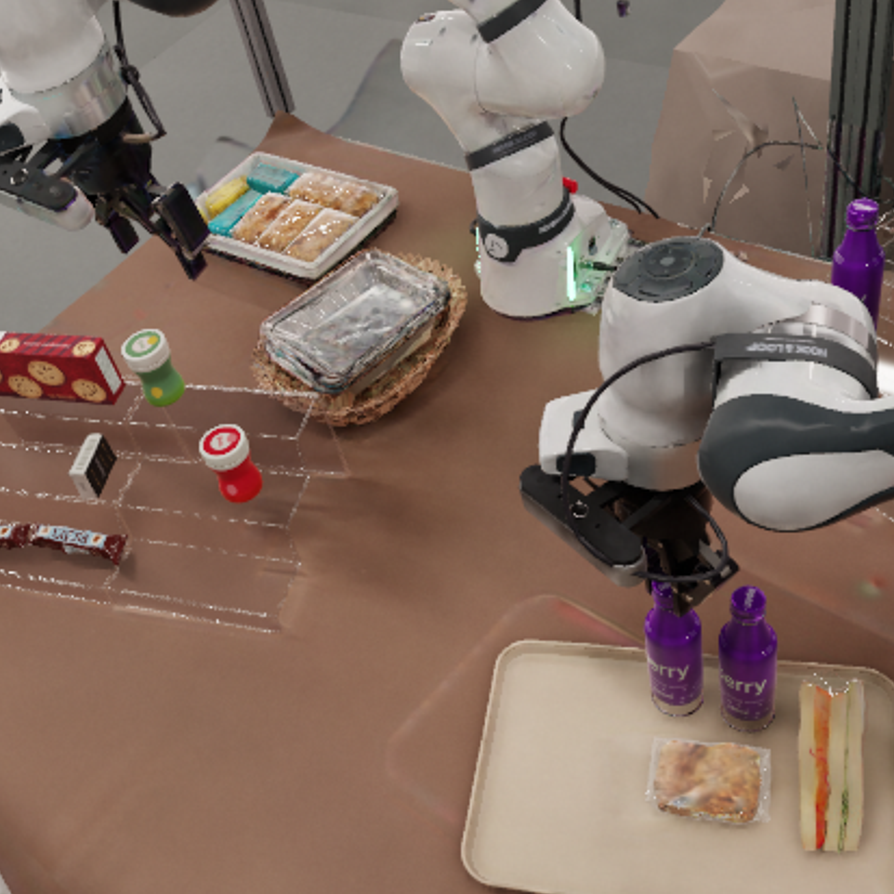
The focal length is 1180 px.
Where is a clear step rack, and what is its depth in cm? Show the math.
Position in the image: (185, 570)
Endpoints: (216, 622), (246, 387)
Size in pixels = √((246 − 216)² + (622 − 387)²) = 237 px
True size ≈ 28.1 cm
Distance = focal length × true size ÷ size in pixels = 1180 × 28.1 ÷ 237 = 139.9 cm
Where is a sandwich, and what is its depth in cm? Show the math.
Position in the image: (825, 715)
Endpoints: (833, 673), (833, 850)
Size in pixels = 850 − 673 = 177 px
True size ≈ 15.4 cm
Distance = focal length × true size ÷ size in pixels = 1180 × 15.4 ÷ 177 = 102.7 cm
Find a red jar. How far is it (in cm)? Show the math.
Position in the image: (230, 451)
Endpoints: (214, 426), (251, 499)
Size in pixels = √((251 − 214)² + (499 − 426)²) = 82 px
True size ≈ 9.5 cm
Distance = focal length × true size ÷ size in pixels = 1180 × 9.5 ÷ 82 = 136.7 cm
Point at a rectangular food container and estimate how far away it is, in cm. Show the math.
Position in the image: (399, 319)
Endpoints: (289, 372), (424, 270)
Size in pixels = √((424 − 289)² + (372 − 270)²) = 169 px
True size ≈ 22.9 cm
Distance = focal length × true size ÷ size in pixels = 1180 × 22.9 ÷ 169 = 159.9 cm
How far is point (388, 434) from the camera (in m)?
1.52
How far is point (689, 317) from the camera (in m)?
0.76
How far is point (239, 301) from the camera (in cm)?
179.7
